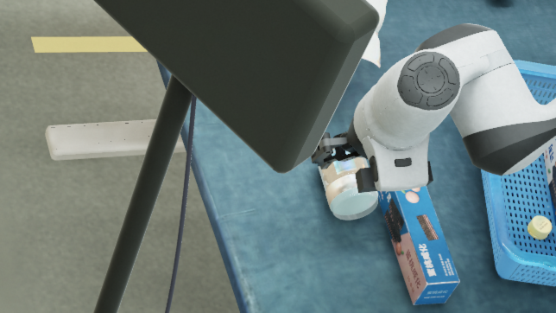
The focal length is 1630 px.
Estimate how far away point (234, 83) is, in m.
1.10
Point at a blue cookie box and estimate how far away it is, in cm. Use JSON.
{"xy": [426, 255], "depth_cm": 214.5}
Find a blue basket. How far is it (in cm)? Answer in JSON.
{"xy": [517, 260], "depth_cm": 211.8}
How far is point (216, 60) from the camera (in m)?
1.10
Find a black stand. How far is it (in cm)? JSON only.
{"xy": [230, 5], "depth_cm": 106.2}
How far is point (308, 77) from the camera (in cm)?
104.1
